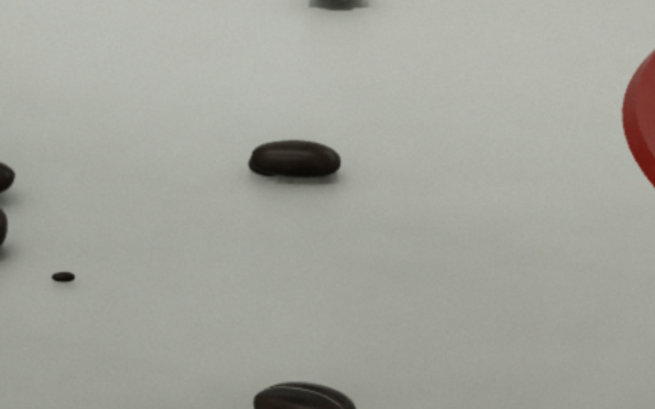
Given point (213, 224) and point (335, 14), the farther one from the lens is point (335, 14).
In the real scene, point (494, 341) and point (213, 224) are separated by 0.05 m, point to point.
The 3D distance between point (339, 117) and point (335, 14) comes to 0.05 m.
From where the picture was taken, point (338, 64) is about 0.64 m away.
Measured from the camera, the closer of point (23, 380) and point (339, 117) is point (23, 380).
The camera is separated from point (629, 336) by 0.54 m.
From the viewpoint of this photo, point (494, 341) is 0.54 m away.
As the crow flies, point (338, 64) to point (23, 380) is 0.13 m.
